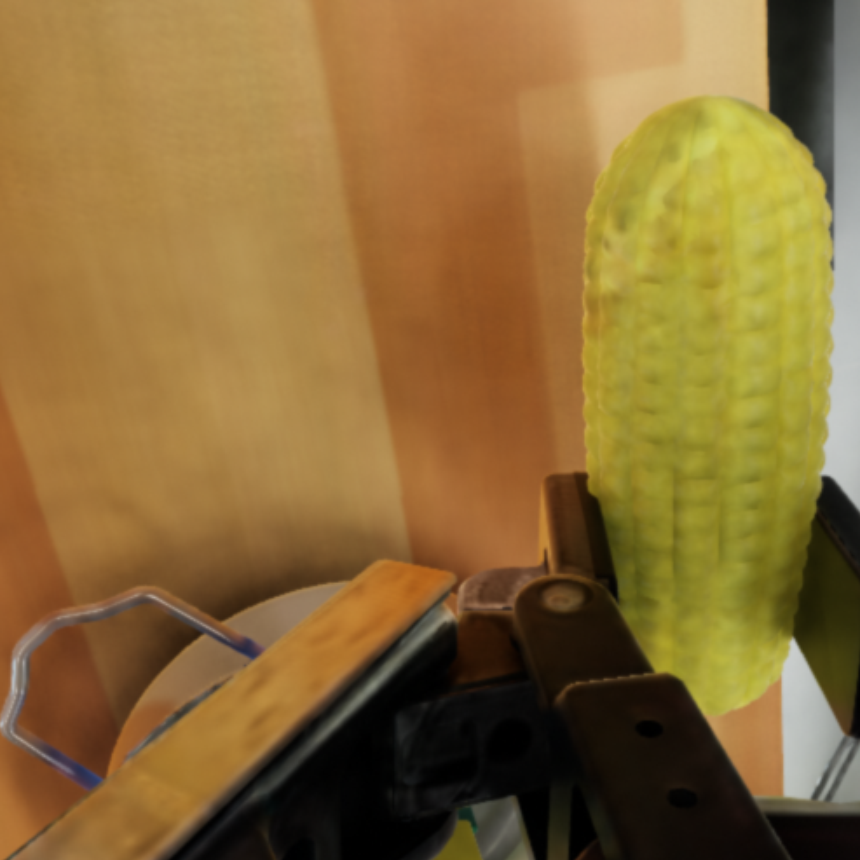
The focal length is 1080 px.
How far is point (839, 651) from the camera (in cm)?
14.0
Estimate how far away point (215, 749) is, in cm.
8.9
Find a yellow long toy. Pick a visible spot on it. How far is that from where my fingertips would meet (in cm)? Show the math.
Where the fingertips would meet: pixel (684, 523), depth: about 16.8 cm
Yellow long toy: pixel (702, 360), depth: about 13.3 cm
Forward = object depth - fingertip depth = 13.3 - 16.8 = -3.5 cm
Right of the fingertips: about -0.4 cm
Down from the fingertips: about -2.4 cm
Total distance = sqrt(forward^2 + right^2 + down^2) = sqrt((-3.5)^2 + (-0.4)^2 + (-2.4)^2) = 4.3 cm
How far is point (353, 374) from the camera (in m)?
0.19
